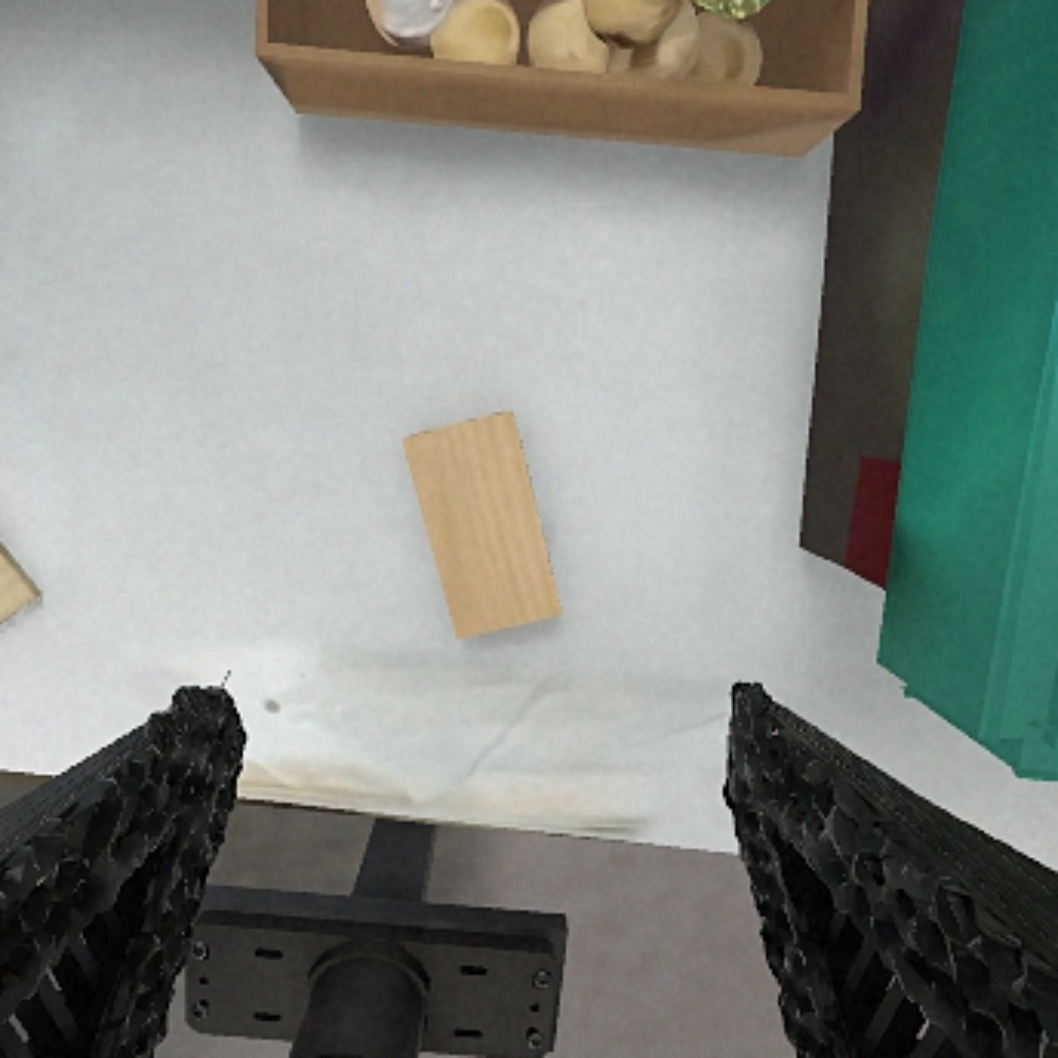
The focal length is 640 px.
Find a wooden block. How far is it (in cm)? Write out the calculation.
Position in the image: (515, 573)
Endpoints: (456, 422), (508, 627)
Apparent size = sqrt((508 - 456)^2 + (627 - 422)^2) = 211 px
Physical size ≈ 9.8 cm
Distance from the camera = focal length * physical size / apparent size = 640 * 9.8 / 211 = 29.7 cm
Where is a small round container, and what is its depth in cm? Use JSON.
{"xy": [422, 4], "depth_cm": 27.0}
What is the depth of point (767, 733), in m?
0.087
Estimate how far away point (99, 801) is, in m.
0.068
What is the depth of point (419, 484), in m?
0.290
